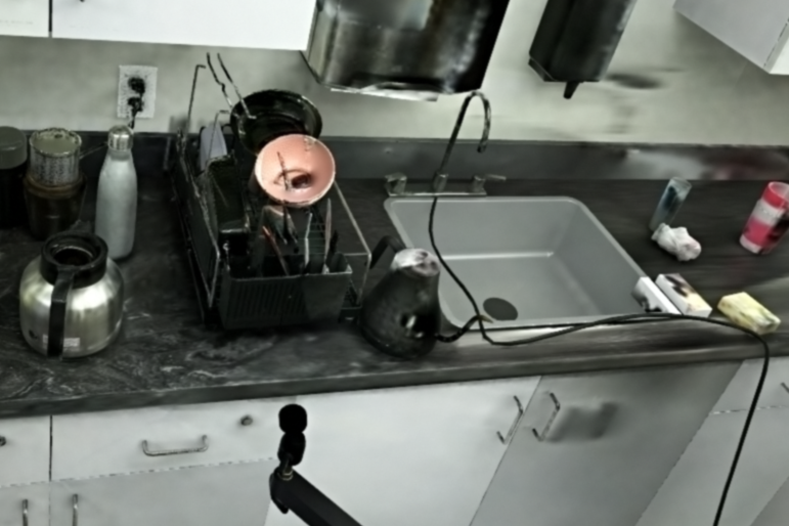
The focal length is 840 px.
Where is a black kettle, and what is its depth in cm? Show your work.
Position in the image: (395, 319)
Opposite edges: (374, 347), (439, 279)
Size in the image = sqrt((439 - 374)**2 + (347 - 279)**2) = 94 px
Real size ~ 16.7 cm
Distance = focal length * real size / size in the image = 840 * 16.7 / 94 = 149.2 cm
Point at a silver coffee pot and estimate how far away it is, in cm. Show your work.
Position in the image: (84, 295)
Opposite edges: (71, 224), (71, 358)
Size in the image = 358 - 224 = 134 px
Real size ~ 21.3 cm
Distance = focal length * real size / size in the image = 840 * 21.3 / 134 = 133.5 cm
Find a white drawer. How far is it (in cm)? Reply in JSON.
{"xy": [233, 422], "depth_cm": 141.0}
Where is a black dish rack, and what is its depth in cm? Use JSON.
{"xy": [200, 234], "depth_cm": 146.5}
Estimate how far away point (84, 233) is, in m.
1.333
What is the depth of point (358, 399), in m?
1.459
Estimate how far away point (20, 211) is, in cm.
156.6
